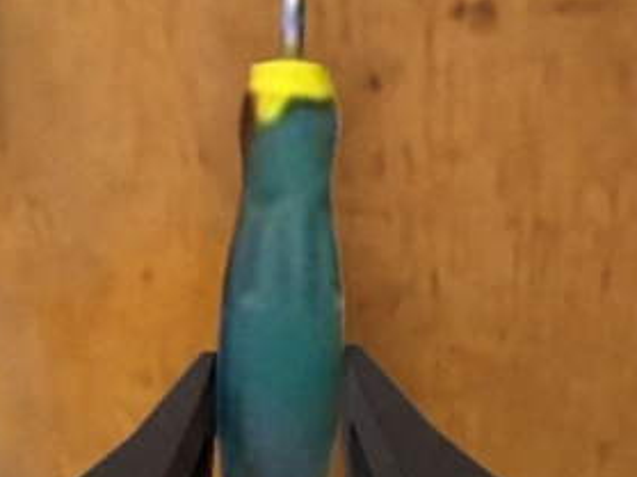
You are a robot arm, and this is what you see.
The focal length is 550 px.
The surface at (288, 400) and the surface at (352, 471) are 1.6 cm apart.
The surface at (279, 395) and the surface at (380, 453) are 2.8 cm apart.
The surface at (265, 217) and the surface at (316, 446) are 4.5 cm apart.
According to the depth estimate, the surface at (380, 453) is 7.7 cm from the camera.
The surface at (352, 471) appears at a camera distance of 9.7 cm.
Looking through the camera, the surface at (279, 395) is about 10.0 cm away.
